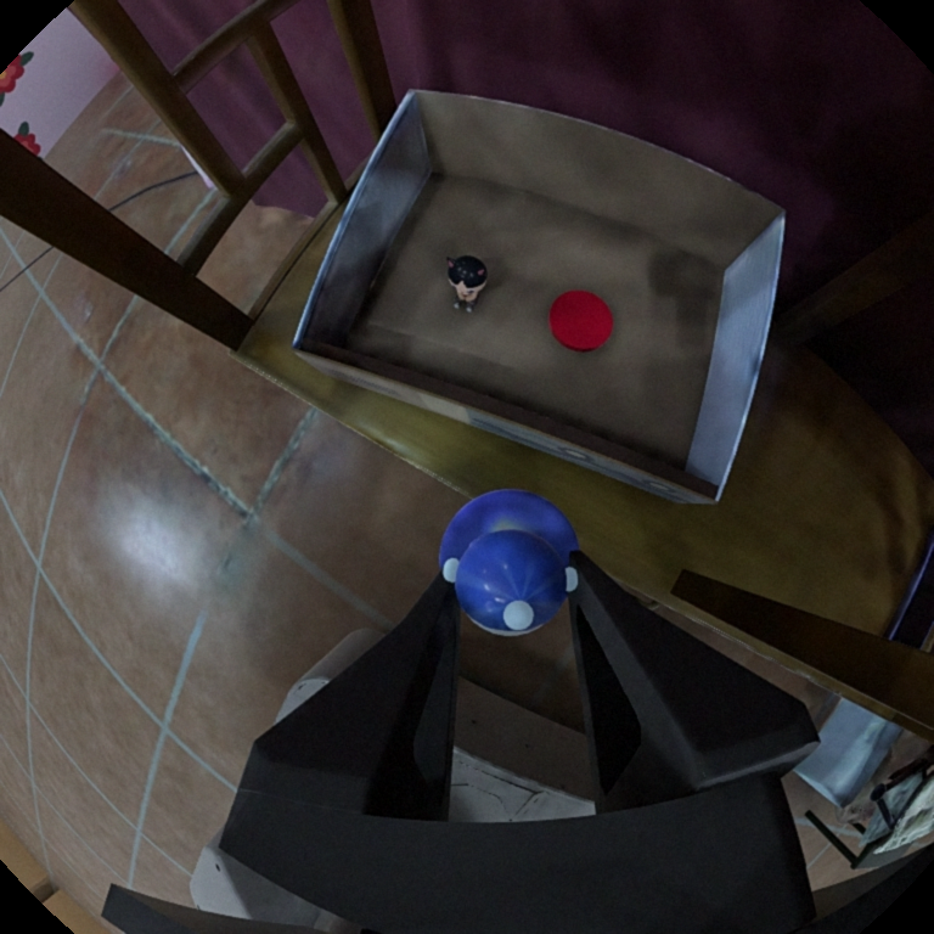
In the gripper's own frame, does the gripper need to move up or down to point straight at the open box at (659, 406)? Down.
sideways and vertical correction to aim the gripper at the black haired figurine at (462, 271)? 2.2 cm to the left, 6.8 cm up.
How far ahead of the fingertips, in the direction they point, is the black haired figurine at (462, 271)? 18.5 cm.
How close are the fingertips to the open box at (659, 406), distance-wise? 20.9 cm.
